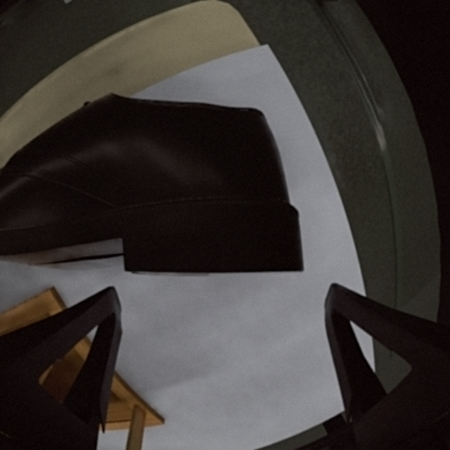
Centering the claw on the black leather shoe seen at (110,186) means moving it 5 cm to the left and 5 cm up.
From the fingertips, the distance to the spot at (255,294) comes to 12 cm.
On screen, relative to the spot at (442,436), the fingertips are higher.
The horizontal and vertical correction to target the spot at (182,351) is 4 cm to the left and 13 cm down.
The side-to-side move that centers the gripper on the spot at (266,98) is 4 cm to the right.
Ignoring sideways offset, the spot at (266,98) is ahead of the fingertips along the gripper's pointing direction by 13 cm.
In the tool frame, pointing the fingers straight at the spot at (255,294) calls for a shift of 3 cm to the right and 7 cm down.
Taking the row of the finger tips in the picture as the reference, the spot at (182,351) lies below it.
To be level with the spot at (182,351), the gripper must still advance 6 cm.
